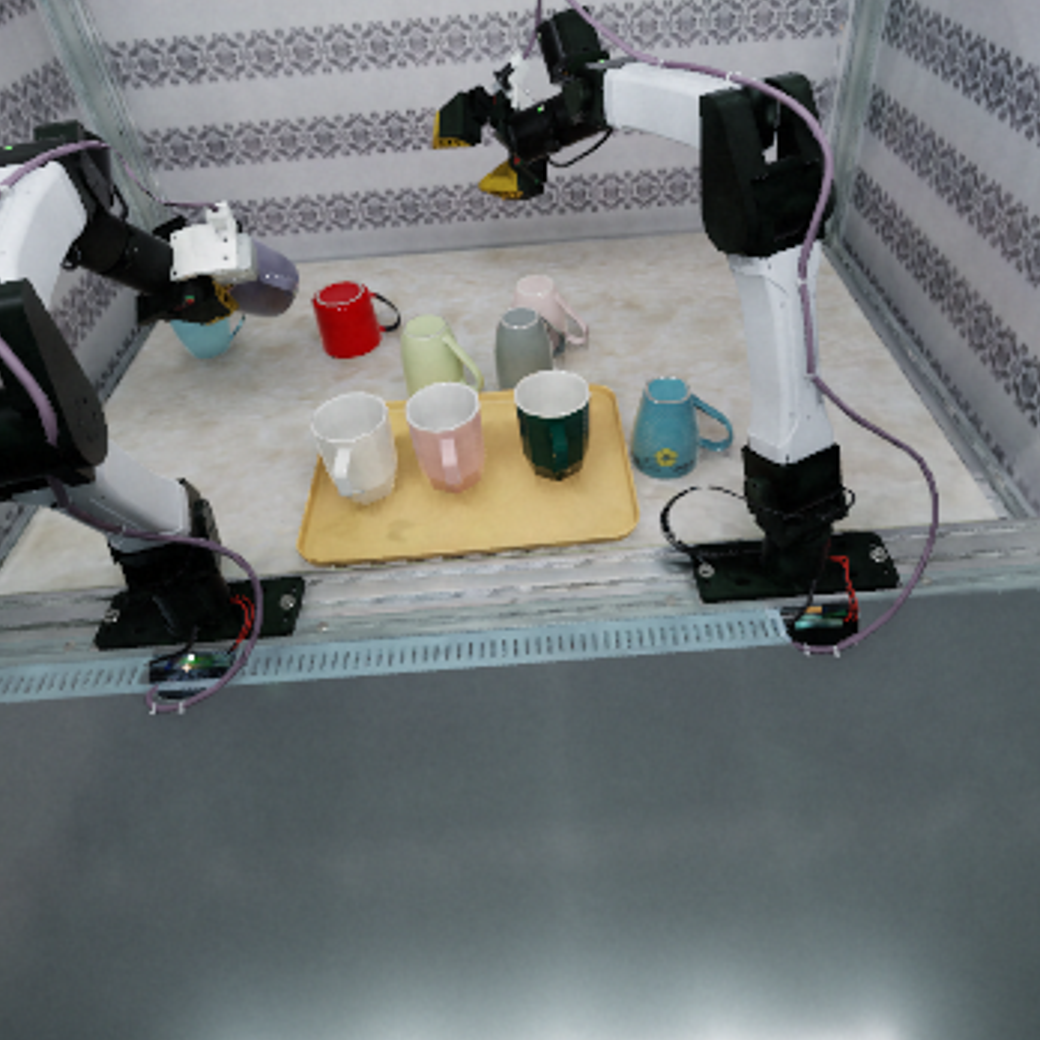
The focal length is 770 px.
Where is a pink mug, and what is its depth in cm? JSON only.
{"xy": [443, 407], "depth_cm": 90.4}
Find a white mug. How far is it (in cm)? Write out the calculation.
Location: (366, 446)
Edges: (340, 397), (381, 498)
Span in pixels = √((381 - 340)² + (498 - 397)²) = 109 px
Physical span ≈ 12.5 cm
Distance from the camera = focal length · physical span / span in pixels = 770 · 12.5 / 109 = 88.3 cm
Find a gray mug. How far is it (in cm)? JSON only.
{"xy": [527, 348], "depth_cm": 99.9}
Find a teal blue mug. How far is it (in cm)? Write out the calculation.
Location: (673, 425)
Edges: (636, 470), (700, 400)
Span in pixels = √((700 - 636)² + (470 - 400)²) = 95 px
Physical span ≈ 11.3 cm
Distance from the camera = focal length · physical span / span in pixels = 770 · 11.3 / 95 = 91.6 cm
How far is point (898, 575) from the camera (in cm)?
77.4
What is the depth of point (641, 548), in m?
0.831
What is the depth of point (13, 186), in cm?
56.0
